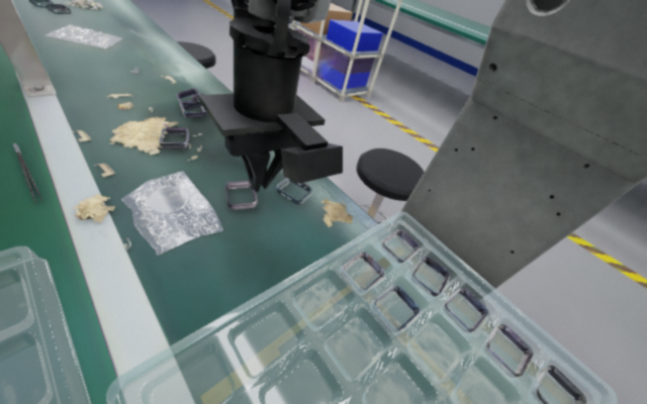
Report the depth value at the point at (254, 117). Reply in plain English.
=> It's roughly 23.7 cm from the lens.
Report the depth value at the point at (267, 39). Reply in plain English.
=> It's roughly 19.5 cm from the lens.
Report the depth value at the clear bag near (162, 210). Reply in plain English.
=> It's roughly 35.5 cm from the lens.
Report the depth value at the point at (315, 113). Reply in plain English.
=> It's roughly 27.6 cm from the lens.
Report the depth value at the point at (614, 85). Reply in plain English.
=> It's roughly 20.9 cm from the lens.
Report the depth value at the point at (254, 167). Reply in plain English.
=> It's roughly 26.2 cm from the lens.
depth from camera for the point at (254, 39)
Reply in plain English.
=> About 19.5 cm from the camera.
